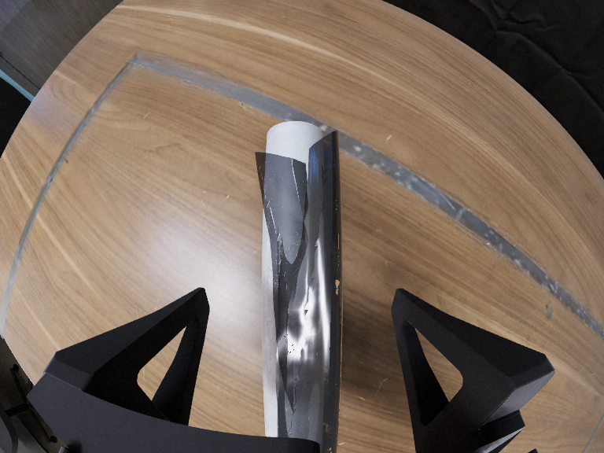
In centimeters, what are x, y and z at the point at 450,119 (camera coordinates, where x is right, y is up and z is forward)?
(16.1, 11.7, 23.6)

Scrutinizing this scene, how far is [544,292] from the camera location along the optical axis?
0.205 metres

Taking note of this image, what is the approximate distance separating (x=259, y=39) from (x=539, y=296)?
443mm

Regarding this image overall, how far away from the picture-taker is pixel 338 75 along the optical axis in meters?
0.242

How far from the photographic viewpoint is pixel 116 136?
228 mm

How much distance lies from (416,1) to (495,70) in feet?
0.491

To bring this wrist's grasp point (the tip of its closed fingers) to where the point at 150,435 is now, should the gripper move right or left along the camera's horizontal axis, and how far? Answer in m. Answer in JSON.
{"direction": "left", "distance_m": 0.028}

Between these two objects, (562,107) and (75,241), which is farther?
(562,107)

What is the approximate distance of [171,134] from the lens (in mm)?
228

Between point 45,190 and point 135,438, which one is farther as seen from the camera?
point 45,190

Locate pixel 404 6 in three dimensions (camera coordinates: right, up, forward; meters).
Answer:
(0.150, 0.322, 0.267)

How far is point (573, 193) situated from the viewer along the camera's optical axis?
0.748ft

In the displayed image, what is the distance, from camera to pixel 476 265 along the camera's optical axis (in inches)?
8.27

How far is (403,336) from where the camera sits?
0.100 metres

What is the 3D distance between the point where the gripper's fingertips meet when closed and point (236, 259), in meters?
0.106

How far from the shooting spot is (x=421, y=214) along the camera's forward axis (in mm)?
217

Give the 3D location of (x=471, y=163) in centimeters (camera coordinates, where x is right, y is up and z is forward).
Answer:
(17.7, 6.6, 22.8)

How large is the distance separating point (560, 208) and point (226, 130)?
41.5cm

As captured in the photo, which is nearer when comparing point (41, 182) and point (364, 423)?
point (364, 423)

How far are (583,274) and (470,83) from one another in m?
0.310

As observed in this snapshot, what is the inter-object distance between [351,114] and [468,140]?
13.3 cm

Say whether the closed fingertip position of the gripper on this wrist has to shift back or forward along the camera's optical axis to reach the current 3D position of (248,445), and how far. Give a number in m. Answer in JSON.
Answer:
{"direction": "back", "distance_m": 0.083}

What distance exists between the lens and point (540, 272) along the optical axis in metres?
0.209

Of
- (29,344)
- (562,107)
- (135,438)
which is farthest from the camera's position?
(562,107)

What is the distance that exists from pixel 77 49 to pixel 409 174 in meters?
0.560

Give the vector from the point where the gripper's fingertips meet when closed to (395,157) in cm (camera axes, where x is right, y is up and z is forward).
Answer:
(8.8, 9.8, 11.0)

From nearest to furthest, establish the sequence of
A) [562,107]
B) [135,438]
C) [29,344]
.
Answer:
[135,438] → [29,344] → [562,107]
